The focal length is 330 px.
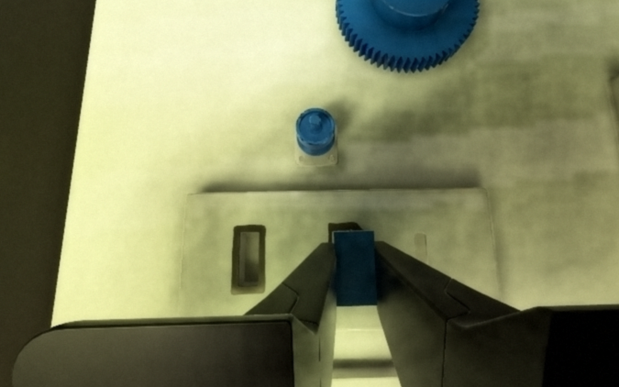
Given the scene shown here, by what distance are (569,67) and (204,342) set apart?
0.18 meters

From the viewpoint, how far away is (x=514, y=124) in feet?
0.45

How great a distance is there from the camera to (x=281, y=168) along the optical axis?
13.9 centimetres

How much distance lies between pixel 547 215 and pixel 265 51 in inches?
5.45

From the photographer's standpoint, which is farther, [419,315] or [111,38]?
[111,38]

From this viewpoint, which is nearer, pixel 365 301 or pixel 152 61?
pixel 365 301

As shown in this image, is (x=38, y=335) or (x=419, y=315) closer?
(x=38, y=335)

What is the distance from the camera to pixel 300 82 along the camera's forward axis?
0.14 meters

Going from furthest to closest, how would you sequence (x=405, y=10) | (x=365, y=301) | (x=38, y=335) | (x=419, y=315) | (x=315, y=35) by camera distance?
(x=315, y=35) > (x=405, y=10) > (x=365, y=301) > (x=419, y=315) > (x=38, y=335)

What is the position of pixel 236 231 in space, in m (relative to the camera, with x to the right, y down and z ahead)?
(-0.027, 0.013, 0.129)

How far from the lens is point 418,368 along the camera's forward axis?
0.234 ft

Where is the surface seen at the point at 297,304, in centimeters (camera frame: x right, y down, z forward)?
(-0.2, 2.0, 6.5)

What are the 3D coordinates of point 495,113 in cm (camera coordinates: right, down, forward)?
(8.2, -3.5, 13.8)

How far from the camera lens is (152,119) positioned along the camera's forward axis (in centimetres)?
14.3

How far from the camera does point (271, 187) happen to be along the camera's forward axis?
13.9 centimetres

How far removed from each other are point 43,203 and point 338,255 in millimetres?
131

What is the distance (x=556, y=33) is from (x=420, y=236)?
0.377 feet

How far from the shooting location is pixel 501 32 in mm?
142

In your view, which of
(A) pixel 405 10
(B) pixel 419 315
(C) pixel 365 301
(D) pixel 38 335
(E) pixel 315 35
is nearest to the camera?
(D) pixel 38 335

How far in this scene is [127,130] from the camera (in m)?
0.14

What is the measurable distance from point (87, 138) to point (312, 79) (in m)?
0.10

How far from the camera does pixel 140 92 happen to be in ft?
0.47
